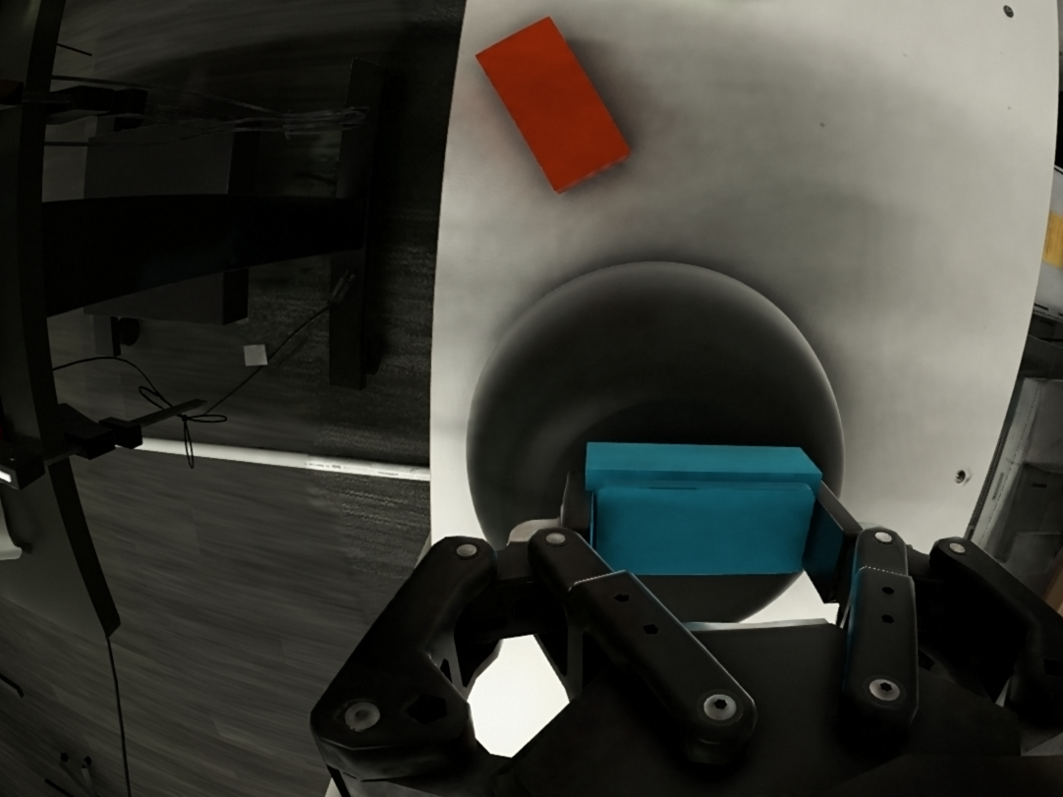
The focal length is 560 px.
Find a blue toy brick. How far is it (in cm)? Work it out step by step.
Position in the image: (746, 497)
Endpoints: (593, 507), (812, 513)
Apparent size = √((812 - 593)² + (513 - 507)²) = 219 px
True size ≈ 5.9 cm
Depth = focal length · true size / apparent size = 560 · 5.9 / 219 = 15.1 cm
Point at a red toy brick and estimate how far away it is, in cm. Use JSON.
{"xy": [554, 113], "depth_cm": 18.1}
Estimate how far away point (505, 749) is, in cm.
33.8
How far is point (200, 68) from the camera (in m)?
0.82
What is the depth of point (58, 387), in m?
1.10
